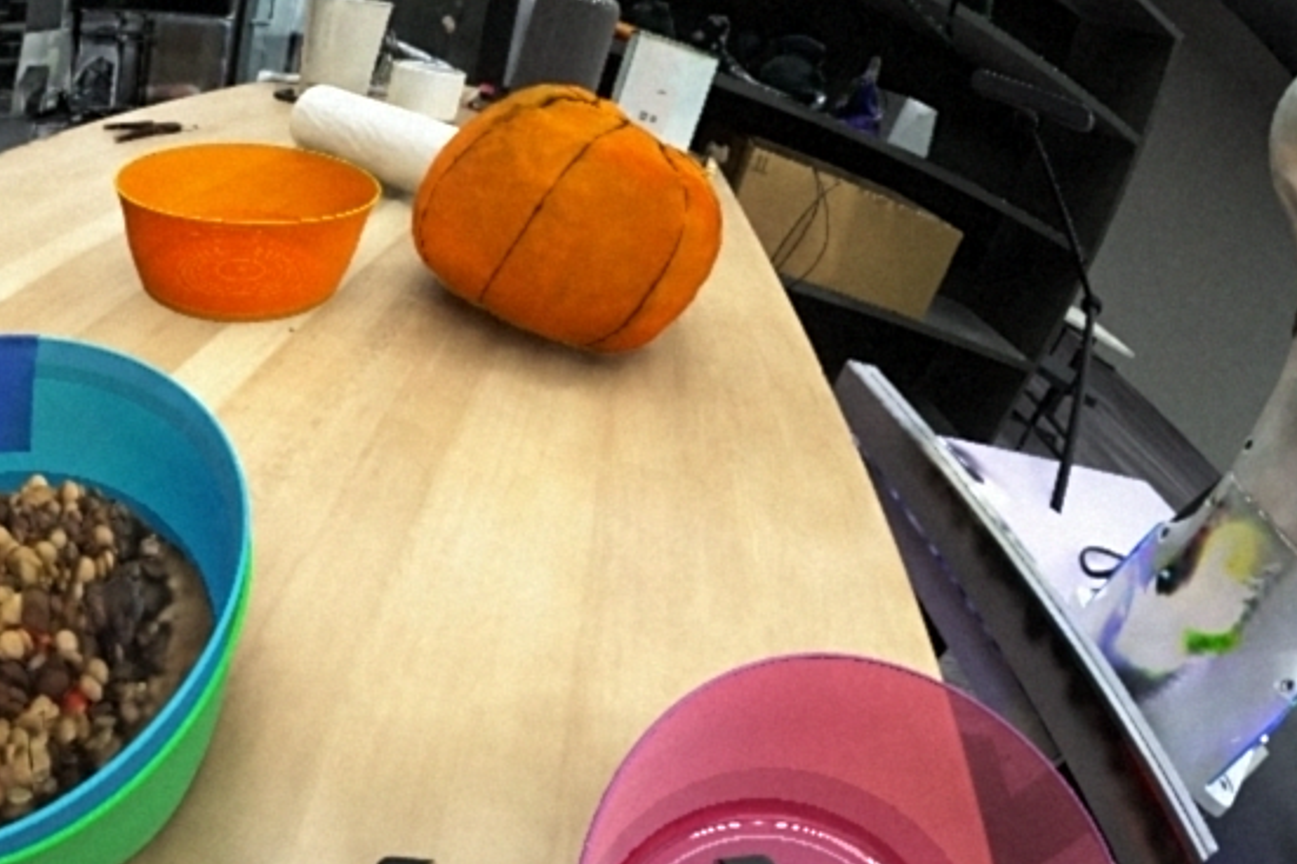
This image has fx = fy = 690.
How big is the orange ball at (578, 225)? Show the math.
Actual size ≈ 12.9 cm
Edges: (445, 142), (695, 298)
Size in pixels = √((695 − 445)² + (298 − 142)²) = 295 px
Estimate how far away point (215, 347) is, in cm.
23.8
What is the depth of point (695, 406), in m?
0.302
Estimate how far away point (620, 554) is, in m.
0.209
